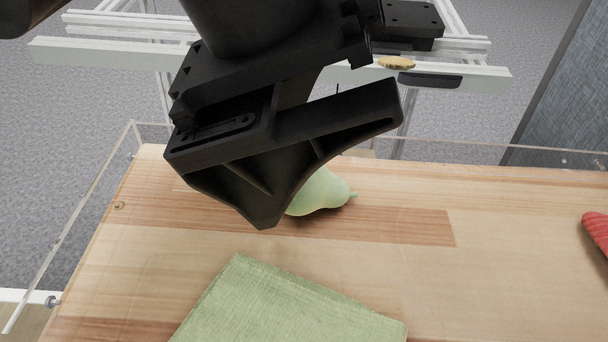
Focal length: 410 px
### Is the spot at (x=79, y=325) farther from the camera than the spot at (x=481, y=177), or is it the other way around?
spot at (x=481, y=177)

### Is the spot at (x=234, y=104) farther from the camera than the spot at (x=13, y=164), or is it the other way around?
spot at (x=13, y=164)

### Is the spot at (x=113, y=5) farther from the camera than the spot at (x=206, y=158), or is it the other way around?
spot at (x=113, y=5)

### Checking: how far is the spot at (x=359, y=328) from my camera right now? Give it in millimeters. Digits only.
202

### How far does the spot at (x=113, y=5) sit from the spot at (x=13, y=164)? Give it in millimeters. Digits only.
870

